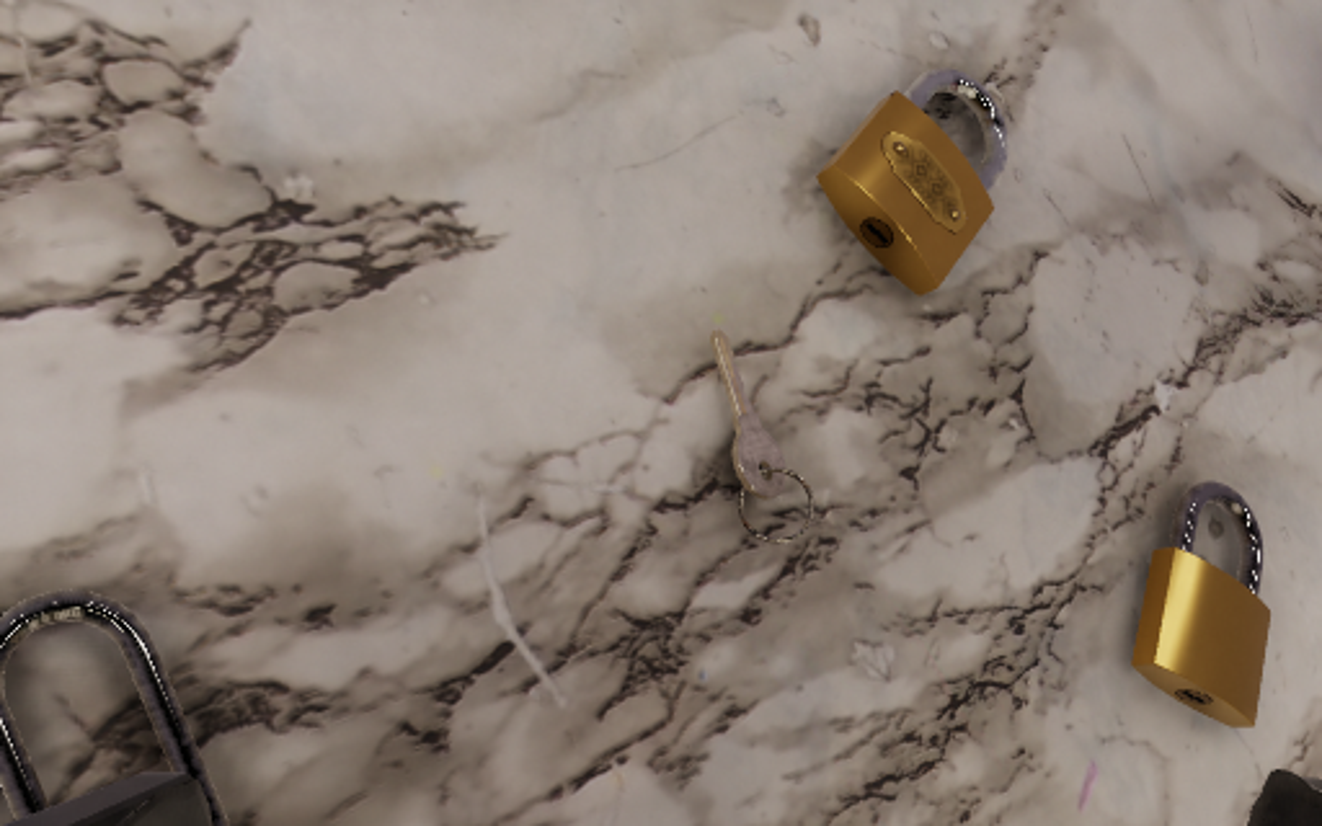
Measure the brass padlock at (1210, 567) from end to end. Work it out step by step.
Actual size ≈ 5.7 cm
Edge pixels: (1191, 706), (1223, 483)
Size in pixels = √((1223 − 1191)² + (706 − 483)²) = 225 px
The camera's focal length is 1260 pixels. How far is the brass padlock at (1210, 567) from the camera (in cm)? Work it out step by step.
Distance = focal length × actual size / size in pixels = 1260 × 5.7 / 225 = 31.9 cm
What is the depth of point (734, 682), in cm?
24.8
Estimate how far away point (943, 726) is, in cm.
27.1
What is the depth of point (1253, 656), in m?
0.31
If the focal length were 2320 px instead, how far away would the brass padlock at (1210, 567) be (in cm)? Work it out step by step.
Distance = focal length × actual size / size in pixels = 2320 × 5.7 / 225 = 58.8 cm
